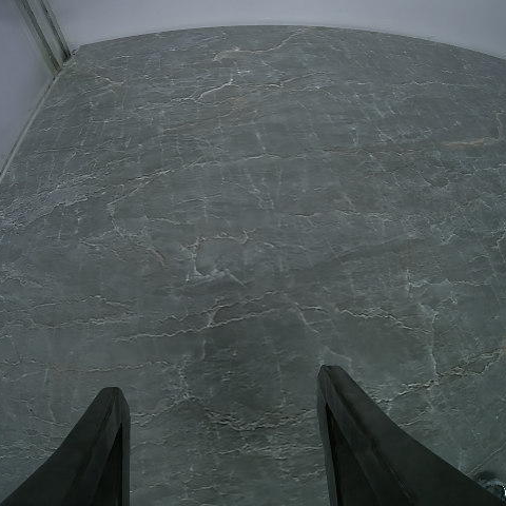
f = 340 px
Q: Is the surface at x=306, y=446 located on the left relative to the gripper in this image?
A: no
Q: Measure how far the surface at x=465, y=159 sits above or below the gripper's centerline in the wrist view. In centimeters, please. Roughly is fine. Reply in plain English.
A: That's 4 cm up, gripper frame.
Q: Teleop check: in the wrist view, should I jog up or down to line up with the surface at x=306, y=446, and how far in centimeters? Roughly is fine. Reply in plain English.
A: I'd say 8 cm down.
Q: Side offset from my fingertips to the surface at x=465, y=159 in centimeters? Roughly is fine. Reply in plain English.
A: Approximately 21 cm to the right.
